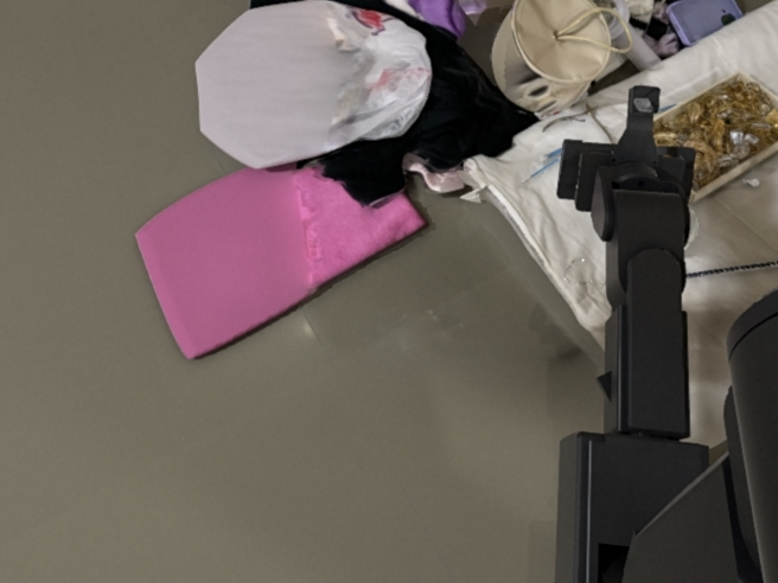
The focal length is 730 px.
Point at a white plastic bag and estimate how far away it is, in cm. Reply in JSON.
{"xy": [378, 74], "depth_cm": 94.9}
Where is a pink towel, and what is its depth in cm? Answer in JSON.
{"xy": [202, 263], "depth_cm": 88.2}
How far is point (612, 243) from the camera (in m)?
0.654
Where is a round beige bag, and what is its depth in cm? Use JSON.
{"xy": [534, 76], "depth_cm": 92.2}
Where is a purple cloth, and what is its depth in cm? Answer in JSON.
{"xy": [437, 12], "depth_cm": 103.1}
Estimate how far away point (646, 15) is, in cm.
110.6
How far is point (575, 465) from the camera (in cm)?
55.2
